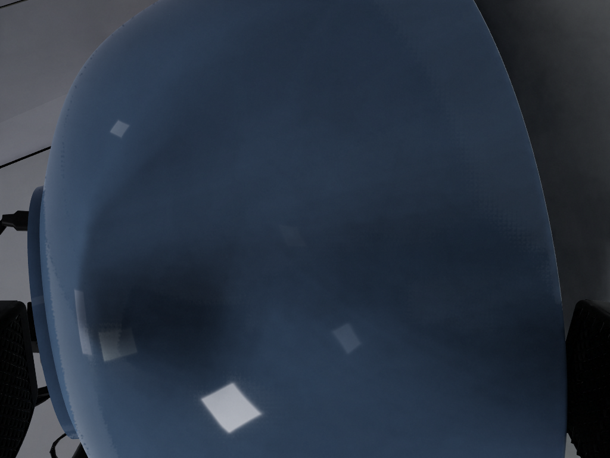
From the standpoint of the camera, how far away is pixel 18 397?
4.50 inches

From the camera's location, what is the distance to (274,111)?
4.92 inches

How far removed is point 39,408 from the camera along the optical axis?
713 millimetres

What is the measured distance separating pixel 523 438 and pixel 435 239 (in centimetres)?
4.1

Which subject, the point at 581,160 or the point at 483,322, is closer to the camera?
the point at 483,322

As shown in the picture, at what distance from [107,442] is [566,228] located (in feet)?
0.40

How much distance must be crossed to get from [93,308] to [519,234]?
8.3 centimetres

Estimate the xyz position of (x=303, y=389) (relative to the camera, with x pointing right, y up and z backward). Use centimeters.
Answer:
(0.0, -2.9, -12.0)

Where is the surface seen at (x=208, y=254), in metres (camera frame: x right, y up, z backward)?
(-0.018, -0.005, -0.122)

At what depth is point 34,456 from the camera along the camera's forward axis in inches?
27.95

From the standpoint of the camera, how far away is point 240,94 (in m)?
0.13

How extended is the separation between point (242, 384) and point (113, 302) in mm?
30

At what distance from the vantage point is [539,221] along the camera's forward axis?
0.12 m

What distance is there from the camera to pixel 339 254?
117 millimetres

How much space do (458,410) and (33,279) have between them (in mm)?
104

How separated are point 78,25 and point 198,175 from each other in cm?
32.9

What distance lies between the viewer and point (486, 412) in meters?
0.12

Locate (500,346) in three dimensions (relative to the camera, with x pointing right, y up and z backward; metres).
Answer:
(0.034, -0.021, -0.117)

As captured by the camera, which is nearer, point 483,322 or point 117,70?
point 483,322

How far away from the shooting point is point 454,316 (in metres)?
0.12

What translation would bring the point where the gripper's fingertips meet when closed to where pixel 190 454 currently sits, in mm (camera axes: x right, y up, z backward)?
(-22, -23, -5)

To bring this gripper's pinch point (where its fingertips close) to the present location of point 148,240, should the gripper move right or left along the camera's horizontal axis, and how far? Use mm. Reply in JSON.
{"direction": "left", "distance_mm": 30}

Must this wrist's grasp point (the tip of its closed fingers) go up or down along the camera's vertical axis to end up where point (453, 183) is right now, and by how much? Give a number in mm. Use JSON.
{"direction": "up", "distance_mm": 29}

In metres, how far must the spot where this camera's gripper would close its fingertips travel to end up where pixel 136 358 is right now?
0.03
